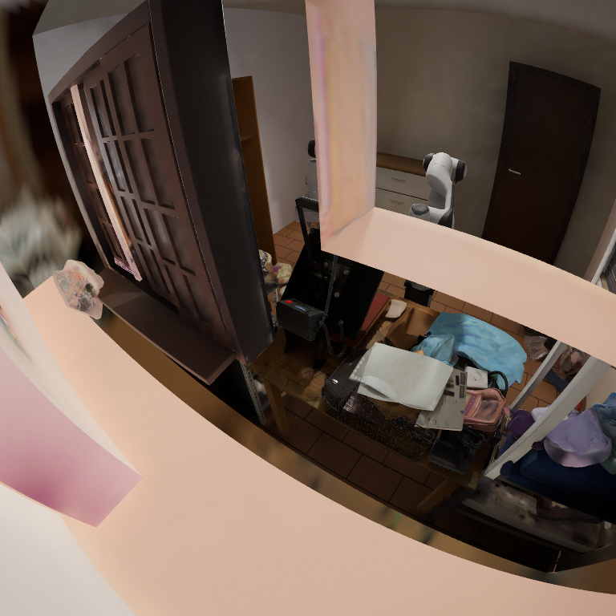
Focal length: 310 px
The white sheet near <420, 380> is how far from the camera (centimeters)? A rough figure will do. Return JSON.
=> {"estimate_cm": 96}
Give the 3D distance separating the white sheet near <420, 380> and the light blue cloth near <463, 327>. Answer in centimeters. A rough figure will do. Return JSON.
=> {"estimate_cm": 52}
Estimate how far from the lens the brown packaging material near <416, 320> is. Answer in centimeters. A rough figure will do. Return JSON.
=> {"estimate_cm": 145}
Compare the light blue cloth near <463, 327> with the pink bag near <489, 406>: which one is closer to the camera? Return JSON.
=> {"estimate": "pink bag"}
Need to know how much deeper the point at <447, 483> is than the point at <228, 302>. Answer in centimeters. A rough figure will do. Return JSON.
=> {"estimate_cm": 22}
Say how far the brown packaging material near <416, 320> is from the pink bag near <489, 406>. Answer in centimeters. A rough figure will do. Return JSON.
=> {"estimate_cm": 58}
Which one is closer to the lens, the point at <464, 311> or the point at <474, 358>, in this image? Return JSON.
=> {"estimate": "point at <474, 358>"}
